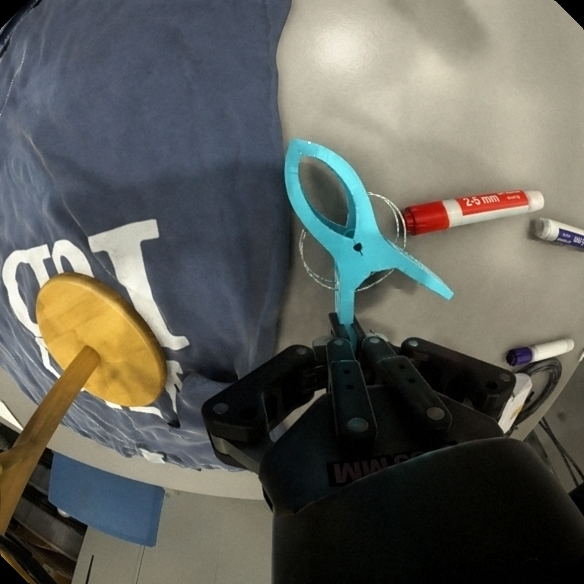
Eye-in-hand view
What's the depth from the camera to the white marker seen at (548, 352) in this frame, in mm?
202 mm.
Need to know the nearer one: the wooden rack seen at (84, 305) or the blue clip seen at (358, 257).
The blue clip.
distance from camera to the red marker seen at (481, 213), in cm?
14 cm.
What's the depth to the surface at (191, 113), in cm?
13 cm.
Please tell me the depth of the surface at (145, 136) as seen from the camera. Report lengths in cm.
13 cm.
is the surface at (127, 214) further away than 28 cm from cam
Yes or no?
No.
